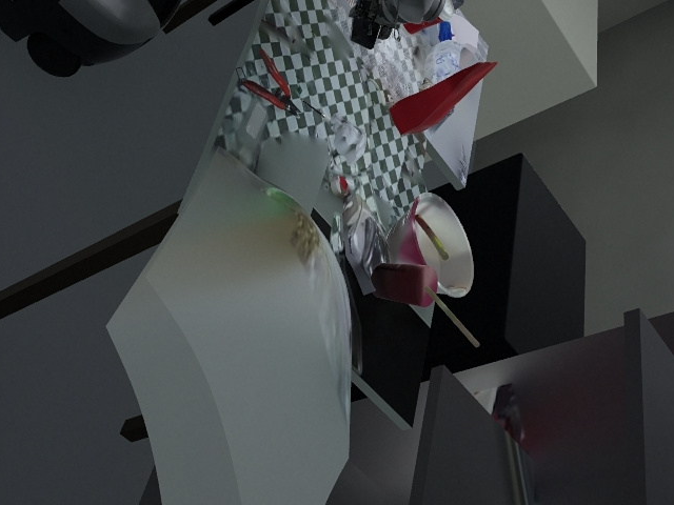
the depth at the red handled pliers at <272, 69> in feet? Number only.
5.9

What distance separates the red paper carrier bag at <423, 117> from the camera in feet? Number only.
7.0

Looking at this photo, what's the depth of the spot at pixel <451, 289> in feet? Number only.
6.4

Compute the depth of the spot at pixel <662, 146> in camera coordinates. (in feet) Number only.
11.4

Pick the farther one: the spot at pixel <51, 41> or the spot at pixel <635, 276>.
spot at pixel <635, 276>

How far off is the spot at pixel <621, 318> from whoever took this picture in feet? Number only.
9.9

